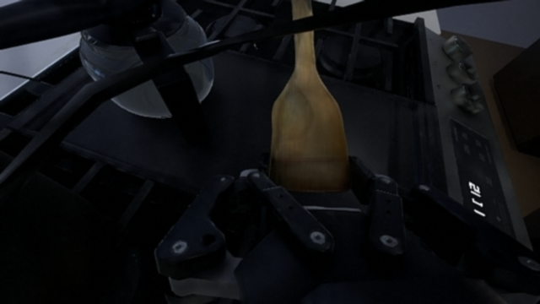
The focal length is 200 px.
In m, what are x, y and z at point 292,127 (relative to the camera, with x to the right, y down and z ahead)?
(0.019, -0.020, 0.163)

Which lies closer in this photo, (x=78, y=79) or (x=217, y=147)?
(x=217, y=147)

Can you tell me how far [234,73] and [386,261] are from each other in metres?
0.29

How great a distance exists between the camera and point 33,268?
0.10 meters

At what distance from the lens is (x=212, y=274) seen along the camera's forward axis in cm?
7.0

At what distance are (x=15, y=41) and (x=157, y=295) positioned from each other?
19.1cm

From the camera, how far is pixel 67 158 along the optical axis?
0.860 ft

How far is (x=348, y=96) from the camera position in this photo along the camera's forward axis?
286 millimetres

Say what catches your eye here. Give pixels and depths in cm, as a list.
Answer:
- wooden spatula (318, 116): 16.6 cm
- range knob (463, 51): 37.7 cm

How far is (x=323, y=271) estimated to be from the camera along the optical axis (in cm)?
6.6

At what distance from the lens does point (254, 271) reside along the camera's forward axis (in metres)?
0.07

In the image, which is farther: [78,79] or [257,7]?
[257,7]

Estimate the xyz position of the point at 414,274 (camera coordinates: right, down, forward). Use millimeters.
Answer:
(49, 41, 66)

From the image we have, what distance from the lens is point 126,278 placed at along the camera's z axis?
0.648 ft

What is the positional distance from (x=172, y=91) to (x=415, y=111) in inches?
12.27

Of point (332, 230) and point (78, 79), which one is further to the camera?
point (78, 79)

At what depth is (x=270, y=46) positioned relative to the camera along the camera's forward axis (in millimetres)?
413

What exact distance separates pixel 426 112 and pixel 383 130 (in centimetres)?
7.6
